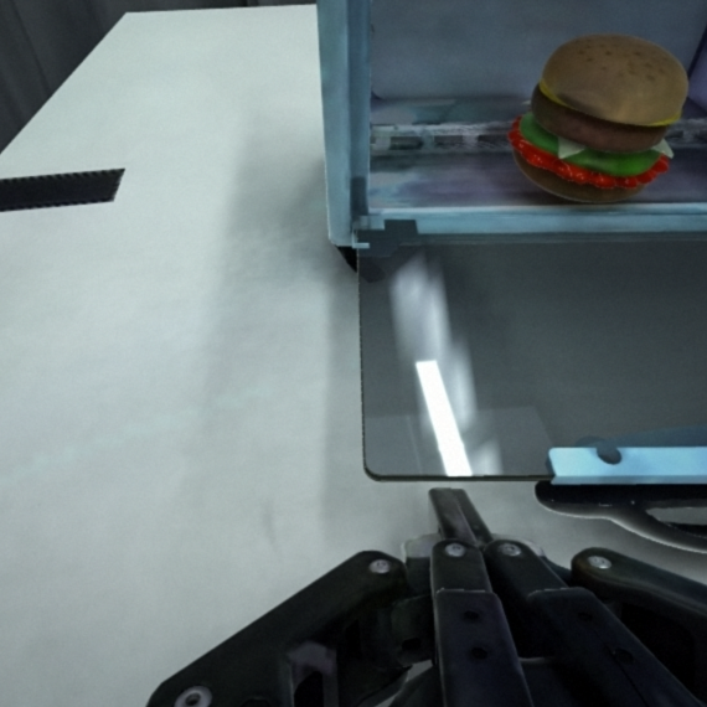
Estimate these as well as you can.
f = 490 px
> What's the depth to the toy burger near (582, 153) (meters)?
0.239 meters
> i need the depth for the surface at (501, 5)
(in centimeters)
32.1 centimeters
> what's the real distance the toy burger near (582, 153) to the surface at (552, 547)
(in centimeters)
18.1 centimeters
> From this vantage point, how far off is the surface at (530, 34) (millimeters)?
333 millimeters
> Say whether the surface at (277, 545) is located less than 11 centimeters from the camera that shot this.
no
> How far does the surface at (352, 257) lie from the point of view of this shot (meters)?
0.283 meters
